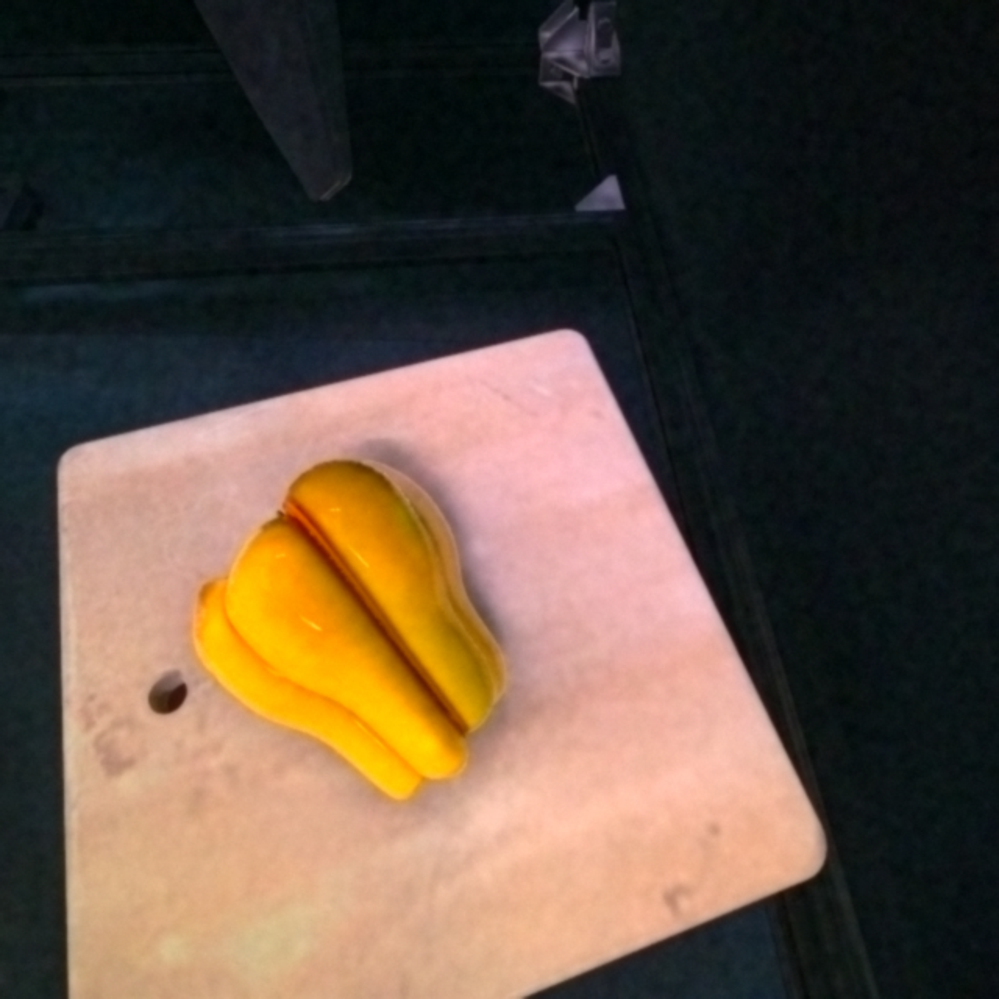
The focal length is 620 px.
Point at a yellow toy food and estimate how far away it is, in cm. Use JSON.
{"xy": [269, 631], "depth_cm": 9.8}
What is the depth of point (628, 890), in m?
0.124
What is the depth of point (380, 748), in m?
0.109
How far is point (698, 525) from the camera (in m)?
0.261
